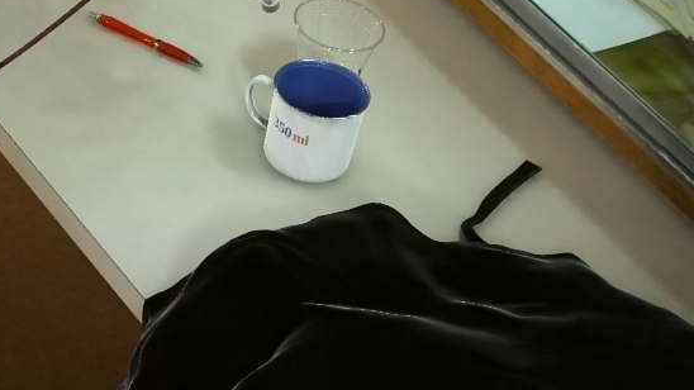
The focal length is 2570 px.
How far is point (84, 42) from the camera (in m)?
2.69
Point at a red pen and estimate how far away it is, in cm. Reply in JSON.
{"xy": [107, 22], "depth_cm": 270.5}
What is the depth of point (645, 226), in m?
2.61
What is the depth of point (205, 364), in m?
2.27
